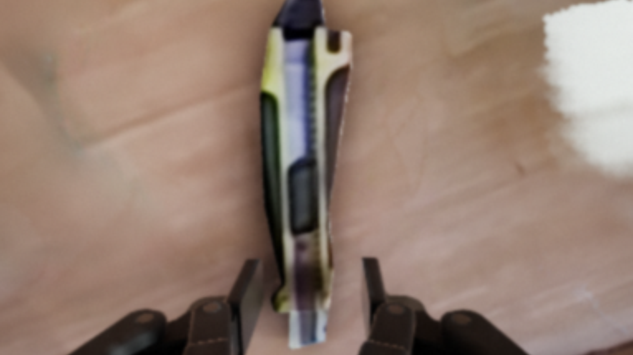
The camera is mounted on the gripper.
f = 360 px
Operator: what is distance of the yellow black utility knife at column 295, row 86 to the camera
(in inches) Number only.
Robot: 5.7
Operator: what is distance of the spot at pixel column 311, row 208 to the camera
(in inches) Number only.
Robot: 6.1
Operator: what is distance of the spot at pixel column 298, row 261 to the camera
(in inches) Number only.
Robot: 6.4
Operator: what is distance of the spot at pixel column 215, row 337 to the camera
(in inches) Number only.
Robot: 4.0
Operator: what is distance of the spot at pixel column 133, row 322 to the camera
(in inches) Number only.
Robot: 4.3
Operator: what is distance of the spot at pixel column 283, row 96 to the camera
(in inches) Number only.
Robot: 5.7
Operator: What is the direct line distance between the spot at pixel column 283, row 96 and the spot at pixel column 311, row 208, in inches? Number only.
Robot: 1.9
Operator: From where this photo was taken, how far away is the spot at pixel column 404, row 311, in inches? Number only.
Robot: 4.5
